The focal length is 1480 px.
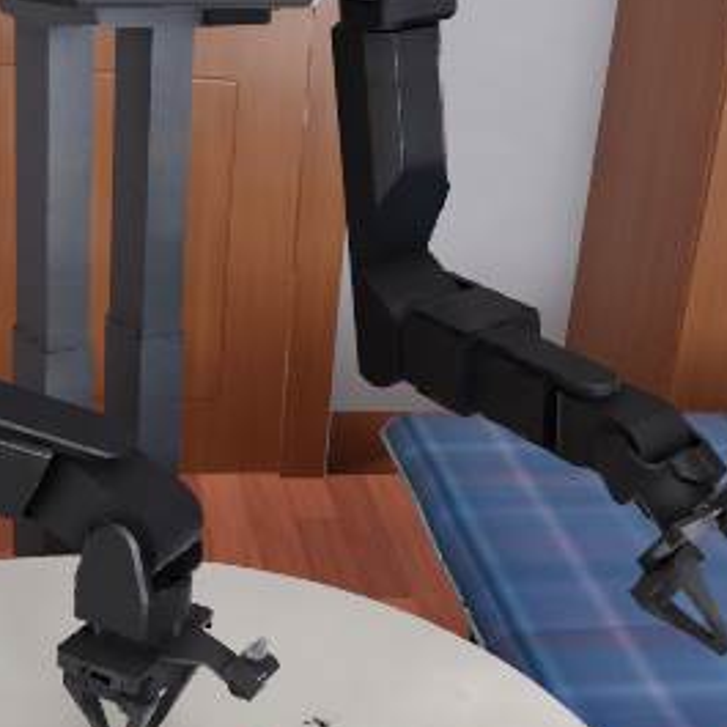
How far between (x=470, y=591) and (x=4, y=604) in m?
0.54

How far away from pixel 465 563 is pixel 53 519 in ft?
2.39

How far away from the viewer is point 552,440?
1.27m

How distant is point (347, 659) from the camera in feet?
3.98

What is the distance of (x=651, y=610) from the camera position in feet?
3.74

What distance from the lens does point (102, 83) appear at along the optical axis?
282.2 centimetres

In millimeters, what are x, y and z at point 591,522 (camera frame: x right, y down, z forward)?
(270, 188, 1738)

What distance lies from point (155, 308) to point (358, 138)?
249mm

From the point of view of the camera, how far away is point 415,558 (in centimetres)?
293.3

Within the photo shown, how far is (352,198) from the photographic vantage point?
4.510 feet

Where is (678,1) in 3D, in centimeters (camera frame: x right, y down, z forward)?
(56.8, -65.0, 266.0)

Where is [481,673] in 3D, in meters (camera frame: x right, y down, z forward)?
(0.097, 0.256, 1.211)

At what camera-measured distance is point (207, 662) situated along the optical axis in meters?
1.00

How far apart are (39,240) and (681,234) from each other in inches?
61.41

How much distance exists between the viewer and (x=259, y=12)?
1.24m

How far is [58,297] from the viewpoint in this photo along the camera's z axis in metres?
1.34
